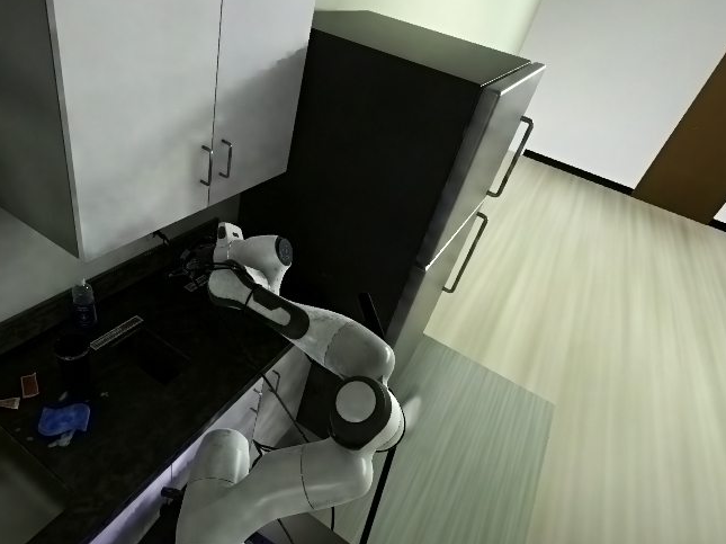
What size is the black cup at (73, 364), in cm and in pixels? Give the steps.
Real size ~ 17.4 cm
Edge pixels: (70, 333), (77, 394)
Apparent size = sqrt((77 - 70)**2 + (394 - 333)**2) = 61 px
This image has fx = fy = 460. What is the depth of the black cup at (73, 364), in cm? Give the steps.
Distance = focal length * real size / apparent size = 460 * 17.4 / 61 = 131.2 cm
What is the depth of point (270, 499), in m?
0.781
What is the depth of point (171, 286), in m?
1.716
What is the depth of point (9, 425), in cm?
118.0
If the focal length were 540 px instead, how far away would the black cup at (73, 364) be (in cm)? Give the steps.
Distance = focal length * real size / apparent size = 540 * 17.4 / 61 = 154.0 cm
